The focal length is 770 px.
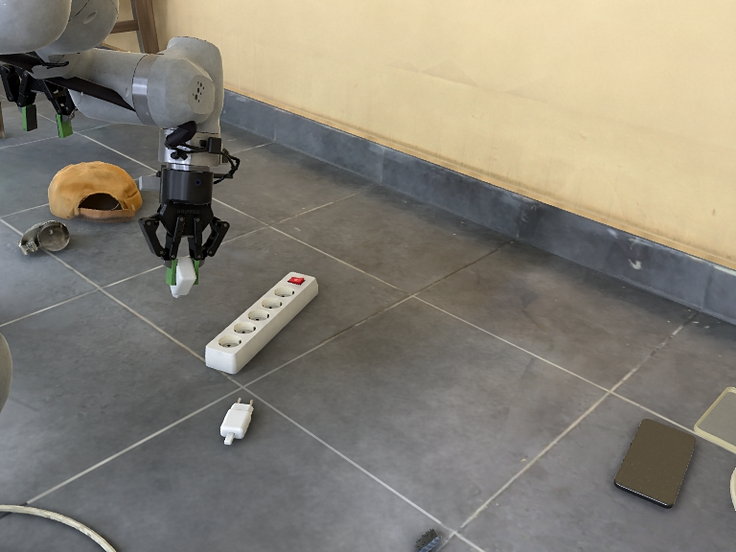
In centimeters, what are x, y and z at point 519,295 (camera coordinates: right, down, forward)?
(28.6, 3.7, 144.4)

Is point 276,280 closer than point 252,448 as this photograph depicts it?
No

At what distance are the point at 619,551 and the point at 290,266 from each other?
0.814 metres

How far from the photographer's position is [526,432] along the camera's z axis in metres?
1.098

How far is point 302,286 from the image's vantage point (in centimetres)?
136.3

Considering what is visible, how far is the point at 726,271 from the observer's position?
136.9cm

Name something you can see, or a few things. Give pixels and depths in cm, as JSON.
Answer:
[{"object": "white charger", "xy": [182, 271], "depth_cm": 114.7}, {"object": "white power strip", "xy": [254, 335], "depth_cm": 121.7}, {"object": "off-white cord", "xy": [107, 548], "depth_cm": 87.1}, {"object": "mustard-yellow cap", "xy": [68, 198], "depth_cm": 161.6}, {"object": "dark smartphone", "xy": [662, 459], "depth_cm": 105.0}, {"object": "silver metal fitting", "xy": [51, 228], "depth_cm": 149.1}]

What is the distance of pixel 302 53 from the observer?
1950 millimetres

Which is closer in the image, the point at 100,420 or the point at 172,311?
the point at 100,420

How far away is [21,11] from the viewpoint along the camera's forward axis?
0.611 m

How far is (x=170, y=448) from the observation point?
103.2 centimetres

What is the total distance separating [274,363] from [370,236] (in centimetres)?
50.2

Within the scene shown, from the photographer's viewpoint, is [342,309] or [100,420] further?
[342,309]

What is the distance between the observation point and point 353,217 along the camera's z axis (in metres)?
1.717

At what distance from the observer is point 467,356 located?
1.257m

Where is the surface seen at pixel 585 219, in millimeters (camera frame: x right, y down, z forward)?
(433, -112, 1529)

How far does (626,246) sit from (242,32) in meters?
1.196

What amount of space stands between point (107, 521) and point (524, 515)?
0.508m
